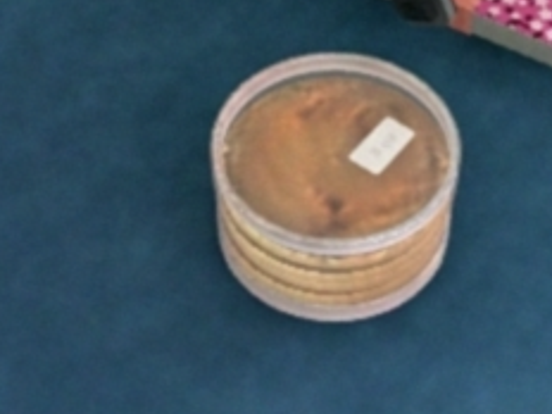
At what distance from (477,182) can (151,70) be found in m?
0.140

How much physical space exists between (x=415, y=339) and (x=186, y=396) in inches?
3.29

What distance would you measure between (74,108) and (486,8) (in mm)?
170

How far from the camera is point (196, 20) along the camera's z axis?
0.693 m

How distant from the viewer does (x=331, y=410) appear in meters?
0.583

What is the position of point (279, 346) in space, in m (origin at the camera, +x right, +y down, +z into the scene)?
(0.001, 0.049, 0.598)

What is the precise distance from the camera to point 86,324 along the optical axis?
23.82 inches

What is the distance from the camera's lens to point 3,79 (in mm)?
674

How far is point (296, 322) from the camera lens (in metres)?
0.604

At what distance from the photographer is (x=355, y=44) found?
2.245 ft

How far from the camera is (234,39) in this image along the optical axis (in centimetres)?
68.6

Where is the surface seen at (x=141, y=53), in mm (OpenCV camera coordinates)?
(-54, -62, 682)

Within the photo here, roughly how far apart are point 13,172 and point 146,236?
6.0cm

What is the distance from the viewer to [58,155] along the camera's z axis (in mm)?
651
